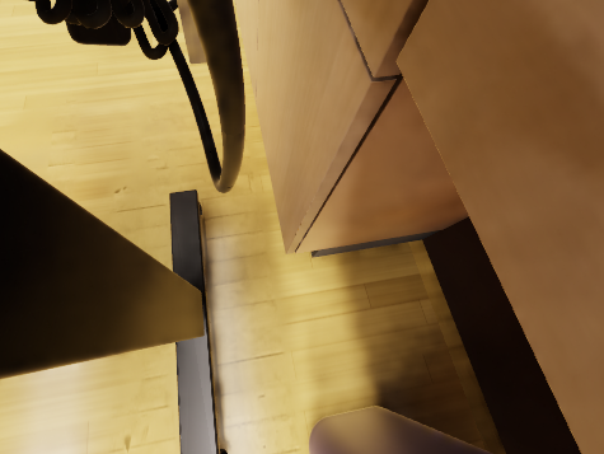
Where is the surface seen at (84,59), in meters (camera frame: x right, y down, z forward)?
(-0.760, -0.583, 0.908)

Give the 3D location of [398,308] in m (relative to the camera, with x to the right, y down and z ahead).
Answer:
(0.223, 0.186, 0.854)

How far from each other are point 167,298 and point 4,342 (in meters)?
0.271

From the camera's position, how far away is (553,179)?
114mm

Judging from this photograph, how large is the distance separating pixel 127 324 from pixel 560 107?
11.10 inches

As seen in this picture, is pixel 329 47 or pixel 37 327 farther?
pixel 329 47

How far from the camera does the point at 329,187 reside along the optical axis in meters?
0.387

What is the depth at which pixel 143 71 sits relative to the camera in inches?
36.61

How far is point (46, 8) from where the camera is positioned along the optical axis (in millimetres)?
100

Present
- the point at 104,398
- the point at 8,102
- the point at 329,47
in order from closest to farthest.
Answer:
the point at 329,47
the point at 104,398
the point at 8,102

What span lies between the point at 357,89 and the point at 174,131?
815 mm

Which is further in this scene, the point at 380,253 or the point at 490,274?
the point at 380,253

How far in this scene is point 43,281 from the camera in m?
0.139

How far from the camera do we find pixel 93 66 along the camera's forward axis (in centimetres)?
90.5

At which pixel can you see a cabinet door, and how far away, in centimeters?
[310, 23], 29.6 centimeters

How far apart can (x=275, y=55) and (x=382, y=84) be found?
13.57 inches

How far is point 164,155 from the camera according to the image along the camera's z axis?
86.1cm

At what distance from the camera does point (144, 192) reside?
2.694ft
